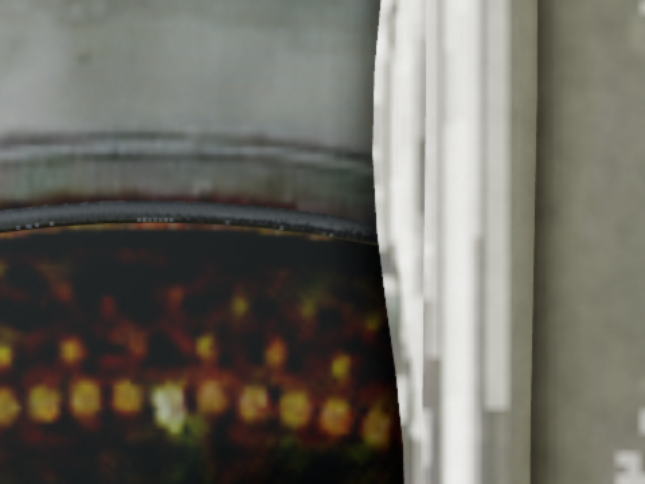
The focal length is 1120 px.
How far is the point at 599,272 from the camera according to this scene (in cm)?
9.9

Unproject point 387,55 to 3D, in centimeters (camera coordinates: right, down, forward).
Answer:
(0.6, -1.6, 10.1)

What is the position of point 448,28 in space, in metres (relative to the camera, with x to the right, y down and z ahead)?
(0.011, -0.018, 0.096)

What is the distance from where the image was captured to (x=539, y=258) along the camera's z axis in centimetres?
9.9

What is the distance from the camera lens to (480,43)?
9.5 cm

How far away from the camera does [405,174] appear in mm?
100

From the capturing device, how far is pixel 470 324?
9.4 centimetres

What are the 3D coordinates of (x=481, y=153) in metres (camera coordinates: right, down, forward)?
(0.013, -0.007, 0.094)

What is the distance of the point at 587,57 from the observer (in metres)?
0.099

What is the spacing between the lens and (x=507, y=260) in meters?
0.095

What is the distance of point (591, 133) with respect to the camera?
99mm

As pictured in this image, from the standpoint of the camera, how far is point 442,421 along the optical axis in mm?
95
